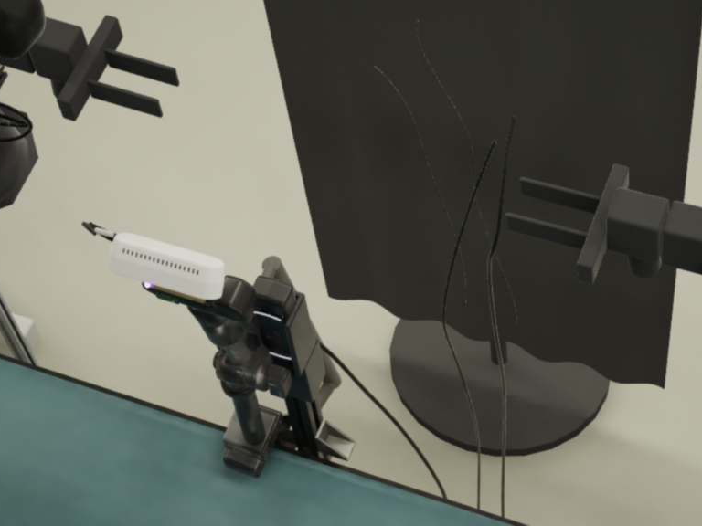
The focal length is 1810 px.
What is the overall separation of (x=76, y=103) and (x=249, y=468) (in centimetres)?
33.1

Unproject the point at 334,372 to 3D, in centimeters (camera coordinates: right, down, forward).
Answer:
(-1.5, 9.7, 161.0)

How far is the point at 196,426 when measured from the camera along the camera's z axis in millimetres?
1538

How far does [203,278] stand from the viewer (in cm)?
126.1

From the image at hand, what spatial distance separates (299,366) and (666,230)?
0.29m

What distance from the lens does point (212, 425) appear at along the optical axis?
5.072 ft

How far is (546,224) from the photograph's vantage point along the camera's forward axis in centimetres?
131.7

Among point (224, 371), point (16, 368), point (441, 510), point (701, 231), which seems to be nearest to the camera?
point (701, 231)

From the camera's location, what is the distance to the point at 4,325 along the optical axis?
7.418ft

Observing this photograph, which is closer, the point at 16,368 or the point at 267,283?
the point at 267,283

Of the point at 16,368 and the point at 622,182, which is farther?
the point at 16,368

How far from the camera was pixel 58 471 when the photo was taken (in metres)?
1.53

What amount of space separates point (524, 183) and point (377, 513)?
1.042 ft

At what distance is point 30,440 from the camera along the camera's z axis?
5.083ft

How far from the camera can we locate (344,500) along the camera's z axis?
4.883 feet

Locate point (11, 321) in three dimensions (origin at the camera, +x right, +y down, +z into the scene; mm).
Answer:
(-422, 73, 2258)

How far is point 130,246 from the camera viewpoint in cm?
127.6

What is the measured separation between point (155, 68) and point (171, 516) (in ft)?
1.21

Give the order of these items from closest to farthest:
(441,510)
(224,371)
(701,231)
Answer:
(701,231), (224,371), (441,510)

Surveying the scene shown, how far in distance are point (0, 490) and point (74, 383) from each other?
0.11 metres

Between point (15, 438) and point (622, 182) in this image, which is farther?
point (15, 438)

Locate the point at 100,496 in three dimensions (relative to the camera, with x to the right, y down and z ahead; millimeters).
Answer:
(-209, 195, 1515)

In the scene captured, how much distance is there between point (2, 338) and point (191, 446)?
0.97 metres
